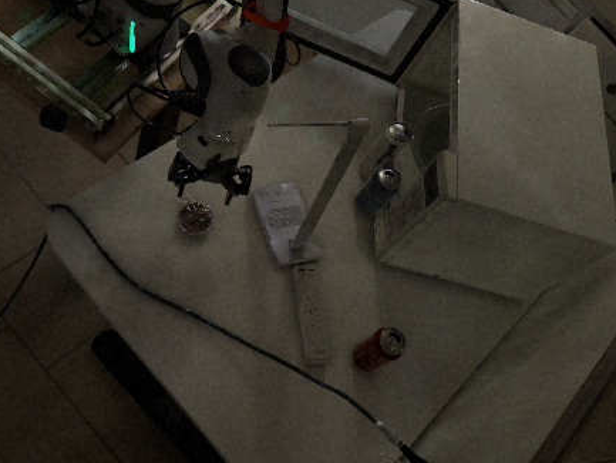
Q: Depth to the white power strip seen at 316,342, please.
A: 1.27 meters
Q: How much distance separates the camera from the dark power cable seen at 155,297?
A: 1.22 meters
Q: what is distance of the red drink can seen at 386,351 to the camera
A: 1.21 meters
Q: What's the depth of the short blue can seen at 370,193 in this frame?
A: 1.41 meters
